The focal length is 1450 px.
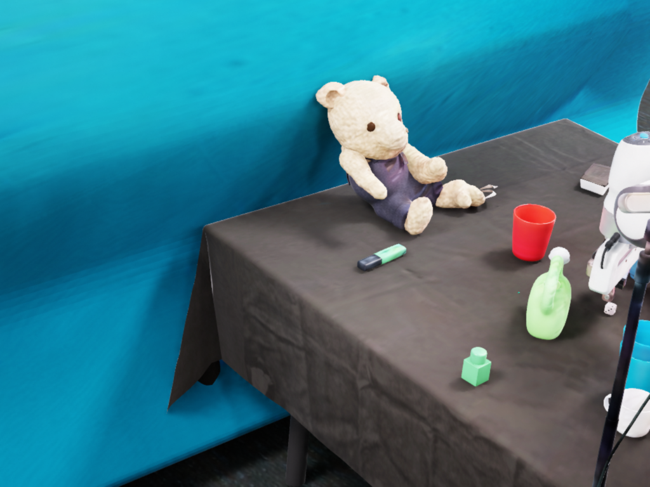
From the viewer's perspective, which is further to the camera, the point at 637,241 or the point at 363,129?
the point at 363,129

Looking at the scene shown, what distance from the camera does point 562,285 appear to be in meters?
2.39

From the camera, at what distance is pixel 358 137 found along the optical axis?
2.62 metres

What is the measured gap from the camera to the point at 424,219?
8.675 ft

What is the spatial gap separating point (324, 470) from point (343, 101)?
79.1 cm

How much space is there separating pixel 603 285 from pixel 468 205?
447 mm

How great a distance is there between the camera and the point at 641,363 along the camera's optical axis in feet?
7.22

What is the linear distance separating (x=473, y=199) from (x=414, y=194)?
12.7 cm

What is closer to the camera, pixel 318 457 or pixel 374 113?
pixel 374 113

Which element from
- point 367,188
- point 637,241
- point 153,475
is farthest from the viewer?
point 153,475

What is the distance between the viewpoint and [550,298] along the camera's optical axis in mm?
2330

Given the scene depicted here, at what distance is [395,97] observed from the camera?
8.718 feet

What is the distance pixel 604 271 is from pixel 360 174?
496 mm

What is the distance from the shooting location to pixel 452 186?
2758mm

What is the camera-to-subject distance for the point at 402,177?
269.5 cm

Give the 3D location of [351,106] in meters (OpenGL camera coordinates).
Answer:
(0.049, 0.248, -2.611)

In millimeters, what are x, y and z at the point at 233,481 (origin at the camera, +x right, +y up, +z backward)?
(-182, -476, -2891)
